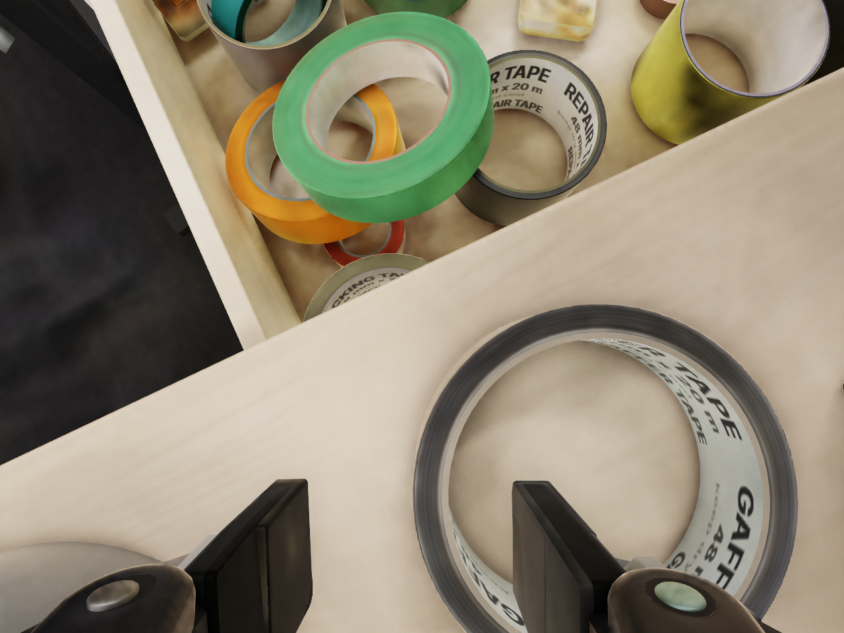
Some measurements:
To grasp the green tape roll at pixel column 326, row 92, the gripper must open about 11.4 cm.
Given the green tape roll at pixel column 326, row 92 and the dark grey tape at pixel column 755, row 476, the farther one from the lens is the green tape roll.
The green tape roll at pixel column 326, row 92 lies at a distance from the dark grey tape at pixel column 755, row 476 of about 25.4 cm.
